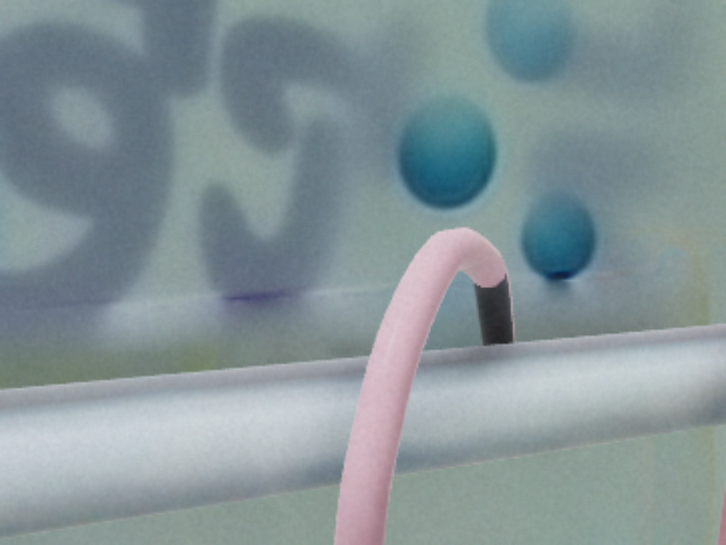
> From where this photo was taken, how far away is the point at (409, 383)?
roughly 0.096 metres
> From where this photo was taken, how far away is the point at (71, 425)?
roughly 0.094 metres
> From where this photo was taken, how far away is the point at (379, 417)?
roughly 0.094 metres
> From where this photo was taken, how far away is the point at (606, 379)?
roughly 0.123 metres
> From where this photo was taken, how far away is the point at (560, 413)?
roughly 0.119 metres
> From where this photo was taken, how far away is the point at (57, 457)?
roughly 0.092 metres
